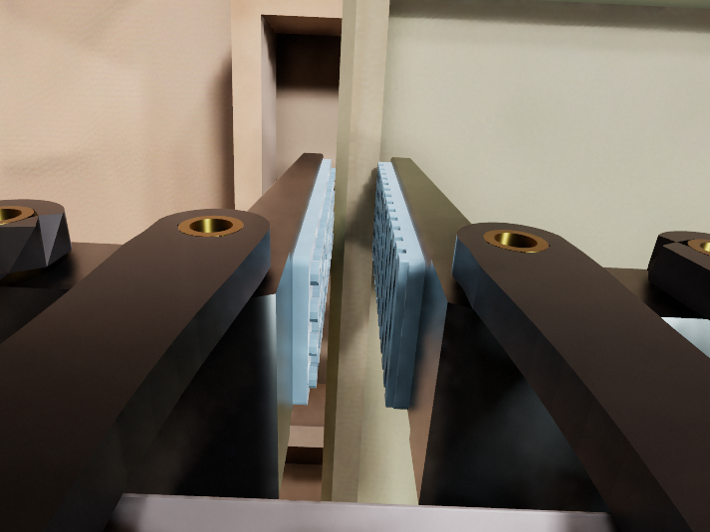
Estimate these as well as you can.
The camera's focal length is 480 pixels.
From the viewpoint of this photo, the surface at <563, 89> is 114 mm away.
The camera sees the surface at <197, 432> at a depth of 48 mm.
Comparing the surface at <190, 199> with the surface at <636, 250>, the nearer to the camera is the surface at <636, 250>.
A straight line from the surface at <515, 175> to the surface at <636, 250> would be 37 mm long.
